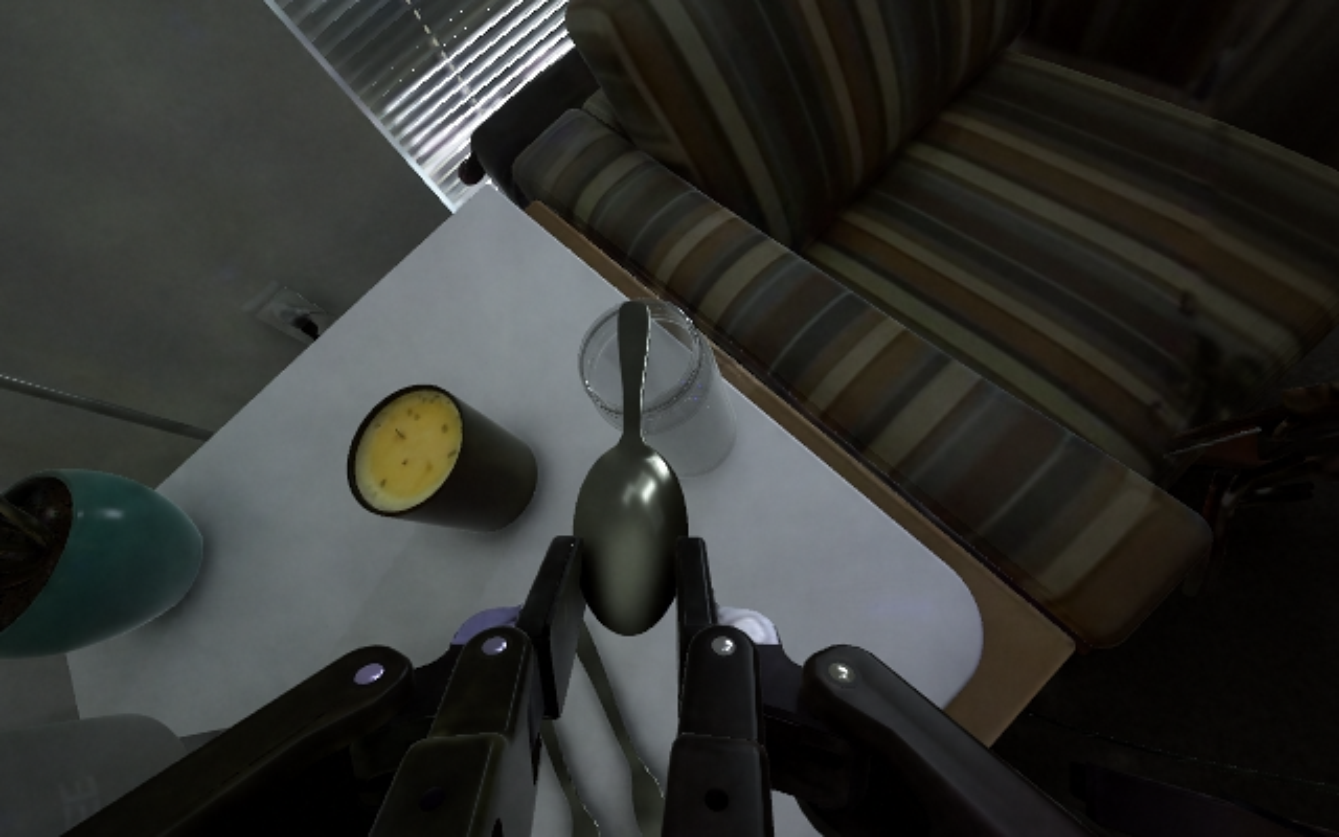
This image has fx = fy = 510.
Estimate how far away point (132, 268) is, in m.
0.699
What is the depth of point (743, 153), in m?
0.571
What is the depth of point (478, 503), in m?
0.346
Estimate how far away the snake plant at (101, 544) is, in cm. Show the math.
True size ≈ 13.5 cm
Edges: (101, 471), (101, 642)
Size in pixels = 642 - 471 = 171 px
Depth = focal length × true size / size in pixels = 510 × 13.5 / 171 = 40.3 cm
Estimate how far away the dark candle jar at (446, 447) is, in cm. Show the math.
True size ≈ 8.8 cm
Edges: (432, 525), (456, 395)
Size in pixels = √((456 - 432)² + (525 - 395)²) = 132 px
Depth = focal length × true size / size in pixels = 510 × 8.8 / 132 = 34.0 cm
